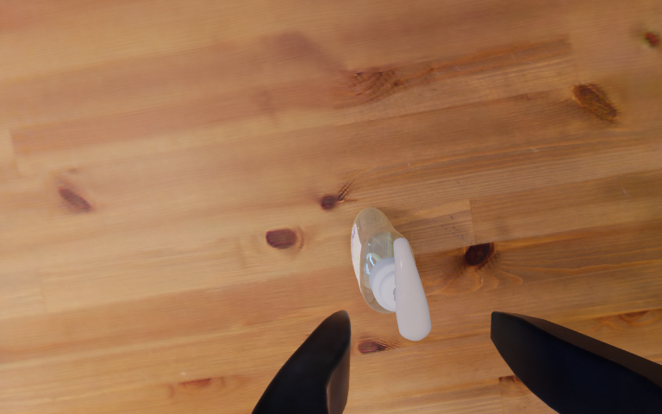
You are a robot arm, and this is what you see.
[request] Report the depth value at the spot at pixel (192, 341).
[reply] Approx. 332mm.
[request] How far away from the viewer does the spot at pixel (52, 56) sit?
[reply] Approx. 320mm.
[request] What's the camera's distance to the spot at pixel (359, 398)?
[reply] Approx. 333mm.
[request] Which object has the greater depth, the spot at pixel (115, 45) or the spot at pixel (596, 400)?
[reply] The spot at pixel (115, 45).
[request] Distance from camera to the spot at pixel (84, 274): does it exceed 200mm? Reply YES or NO.
[reply] YES.
[request] camera to the spot at pixel (609, 88) distance pls
[reply] Approx. 315mm.
[request] Estimate the real-world distance between the spot at pixel (609, 88) and the spot at pixel (192, 341).
[reply] Approx. 489mm.
